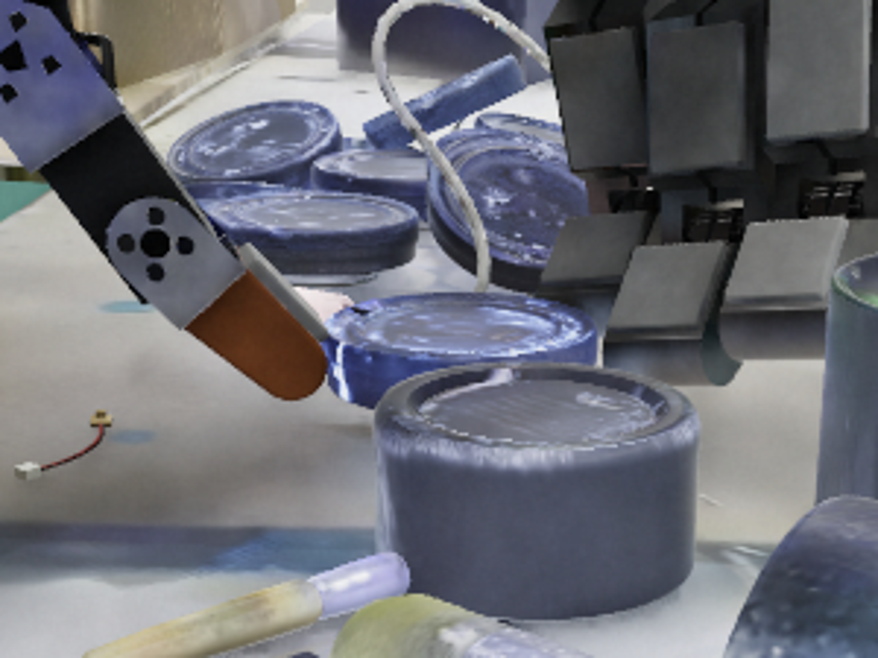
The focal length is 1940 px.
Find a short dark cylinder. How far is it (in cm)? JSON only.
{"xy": [516, 472], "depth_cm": 35.2}
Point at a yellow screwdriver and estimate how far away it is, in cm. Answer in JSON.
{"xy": [194, 630], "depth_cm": 33.7}
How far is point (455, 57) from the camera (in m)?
1.06
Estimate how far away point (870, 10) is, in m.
0.42
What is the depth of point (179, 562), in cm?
38.6
